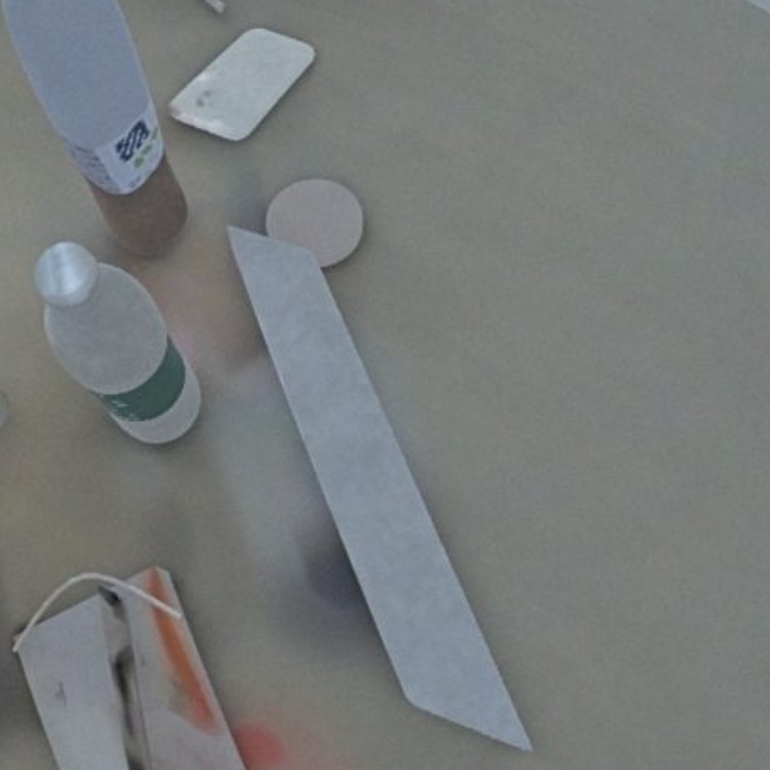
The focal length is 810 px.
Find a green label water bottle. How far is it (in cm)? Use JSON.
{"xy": [147, 369], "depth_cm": 42.9}
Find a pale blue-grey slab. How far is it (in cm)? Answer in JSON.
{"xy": [455, 669], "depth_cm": 47.8}
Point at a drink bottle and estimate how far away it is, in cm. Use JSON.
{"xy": [63, 37], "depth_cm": 34.8}
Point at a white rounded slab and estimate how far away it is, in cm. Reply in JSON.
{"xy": [246, 93], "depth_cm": 61.3}
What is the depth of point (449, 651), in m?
0.48
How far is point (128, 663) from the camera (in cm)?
47.0
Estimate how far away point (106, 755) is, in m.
0.46
